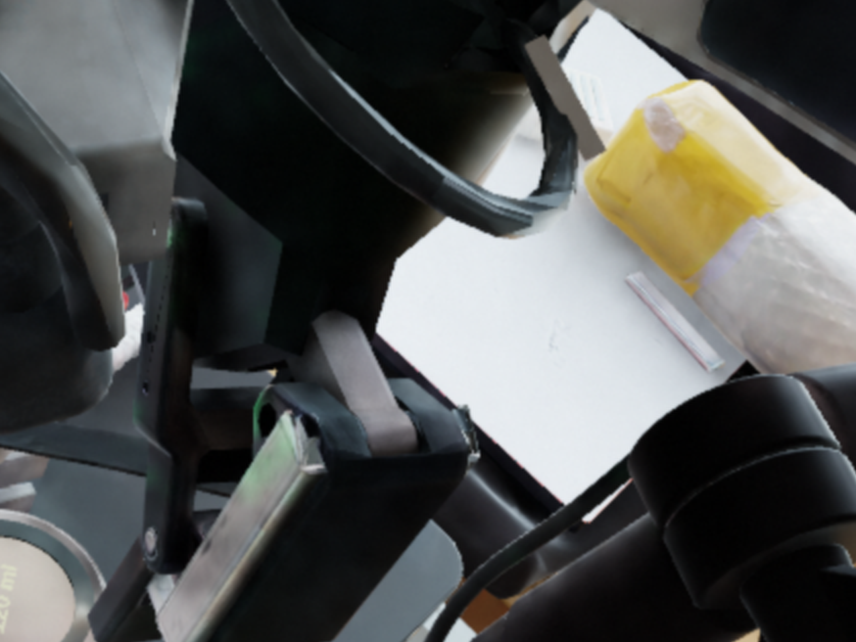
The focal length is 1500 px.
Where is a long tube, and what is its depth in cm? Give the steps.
Pixel: (752, 248)
Endpoints: (719, 331), (841, 200)
Size in the image = √((841 - 719)² + (331 - 200)²) = 179 px
Real size ≈ 7.9 cm
Distance = focal length × real size / size in the image = 1500 × 7.9 / 179 = 66.2 cm
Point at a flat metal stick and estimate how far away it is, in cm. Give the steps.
Pixel: (693, 342)
Endpoints: (631, 274), (718, 370)
Size in the image = √((718 - 631)² + (370 - 274)²) = 130 px
Real size ≈ 5.9 cm
Distance = focal length × real size / size in the image = 1500 × 5.9 / 130 = 68.1 cm
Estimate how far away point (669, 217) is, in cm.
67.7
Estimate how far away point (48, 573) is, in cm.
38.4
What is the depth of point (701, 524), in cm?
24.5
